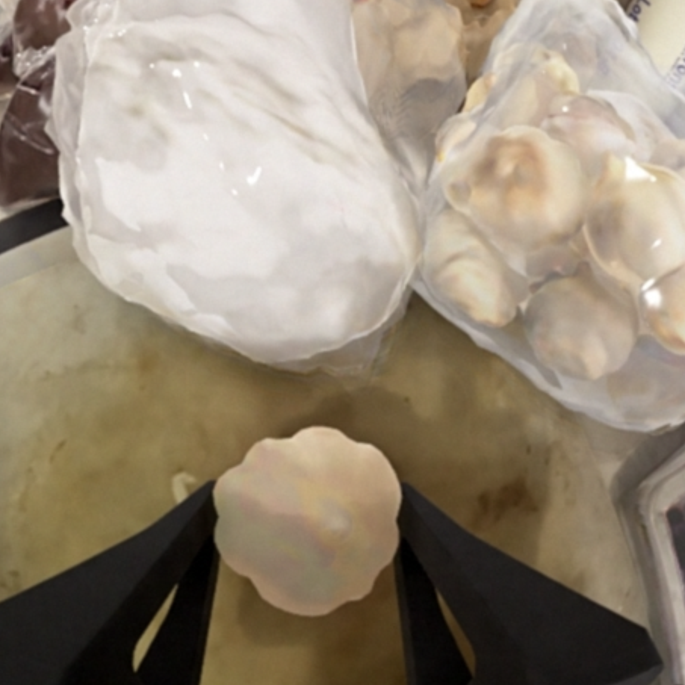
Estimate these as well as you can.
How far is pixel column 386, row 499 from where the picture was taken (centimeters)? Somewhere near 9.2cm.
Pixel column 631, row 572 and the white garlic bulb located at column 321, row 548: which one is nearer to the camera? Pretty sure it's the white garlic bulb located at column 321, row 548.
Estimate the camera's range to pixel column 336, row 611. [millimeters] Around 134mm.
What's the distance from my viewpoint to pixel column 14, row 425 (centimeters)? 13.7cm.
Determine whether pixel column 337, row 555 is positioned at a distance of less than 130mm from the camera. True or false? True
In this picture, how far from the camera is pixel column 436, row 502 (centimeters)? Roughly 15.6cm.
